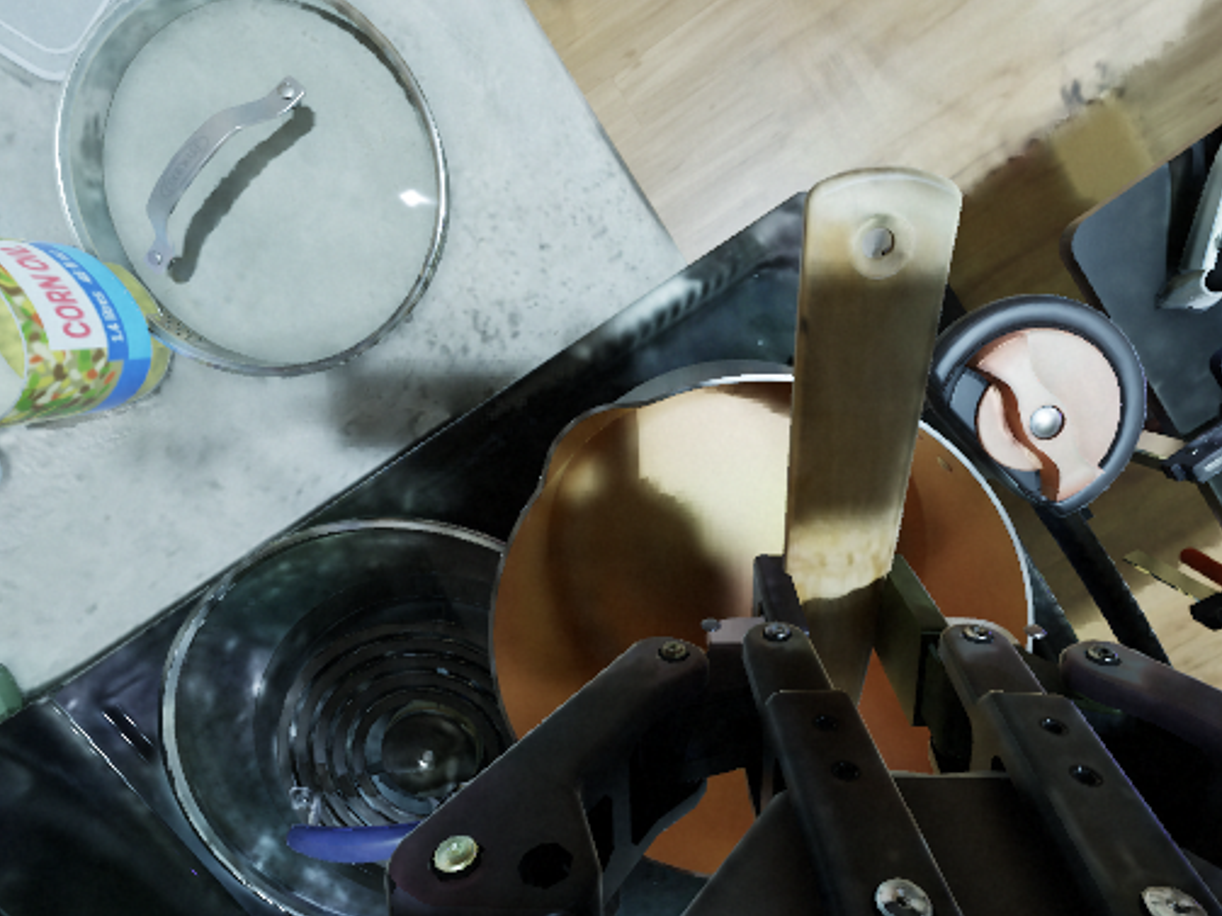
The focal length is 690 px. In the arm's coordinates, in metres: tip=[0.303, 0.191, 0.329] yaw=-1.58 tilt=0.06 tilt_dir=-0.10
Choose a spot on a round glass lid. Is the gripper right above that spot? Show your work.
Round glass lid: pixel (207, 93)
Going straight down, the gripper lands at: (744, 428)
Offset right in the picture ≈ -0.295 m
Offset up in the picture ≈ 0.181 m
Picture right, in the arm's axes = (cos(yaw), sin(yaw)) = (cos(-1.58), sin(-1.58)) = (-0.009, -1.000)
Picture up, in the arm's axes = (-sin(yaw), cos(yaw)) = (1.000, -0.009)
Move = offset right × picture right + offset up × picture up = -0.295 × (-0.009, -1.000) + 0.181 × (1.000, -0.009) = (0.184, 0.293) m
Target = tip + move = (0.303, 0.191) + (0.184, 0.293) = (0.487, 0.484) m
Distance to move = √(0.184² + 0.293²) = 0.346 m
Lined up (within 0.02 m)? 0.346 ≥ 0.02, so no
